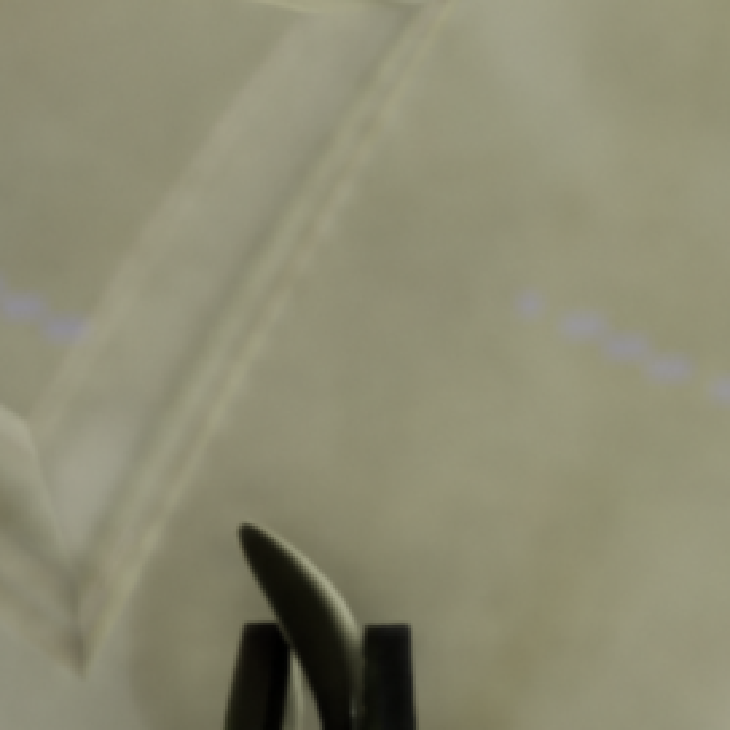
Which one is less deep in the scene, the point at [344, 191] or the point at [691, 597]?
The point at [691, 597].
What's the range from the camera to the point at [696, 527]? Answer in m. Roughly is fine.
0.14 m.
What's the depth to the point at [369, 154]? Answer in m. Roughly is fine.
0.18 m.
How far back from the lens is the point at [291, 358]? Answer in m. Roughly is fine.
0.16 m.
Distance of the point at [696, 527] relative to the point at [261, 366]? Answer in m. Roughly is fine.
0.11 m.
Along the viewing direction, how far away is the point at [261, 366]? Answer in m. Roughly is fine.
0.16 m.
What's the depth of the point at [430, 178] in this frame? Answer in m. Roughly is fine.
0.17 m.
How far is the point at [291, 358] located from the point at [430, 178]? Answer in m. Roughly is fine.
0.06 m.
